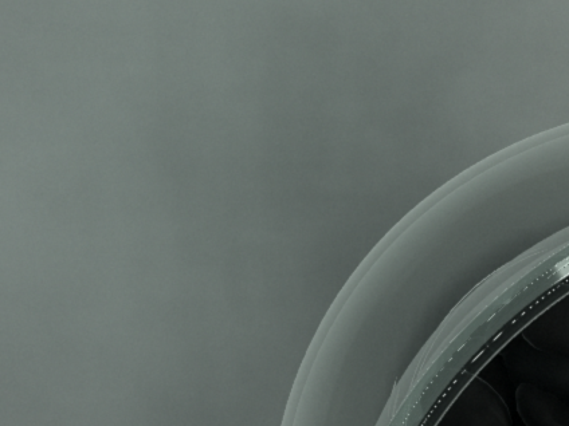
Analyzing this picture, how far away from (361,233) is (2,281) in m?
0.054

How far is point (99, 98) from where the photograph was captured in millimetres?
170

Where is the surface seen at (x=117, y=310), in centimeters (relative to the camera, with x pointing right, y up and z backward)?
(-2.5, -1.4, -17.3)

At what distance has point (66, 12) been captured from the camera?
6.64 inches

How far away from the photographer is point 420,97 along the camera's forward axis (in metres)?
0.169

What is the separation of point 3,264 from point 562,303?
9.3cm

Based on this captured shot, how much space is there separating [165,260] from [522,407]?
0.075 metres

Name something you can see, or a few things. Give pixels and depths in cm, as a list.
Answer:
- clear glass coffee cup (409,283): 11.3 cm

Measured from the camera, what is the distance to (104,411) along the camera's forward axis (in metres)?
0.174

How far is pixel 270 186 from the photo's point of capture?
171 mm

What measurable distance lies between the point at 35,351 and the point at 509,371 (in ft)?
0.278

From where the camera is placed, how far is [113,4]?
0.168 meters

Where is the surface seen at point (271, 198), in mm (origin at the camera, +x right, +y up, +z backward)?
(-2, 2, -171)

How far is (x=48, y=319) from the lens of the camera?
0.567ft

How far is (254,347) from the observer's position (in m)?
0.173
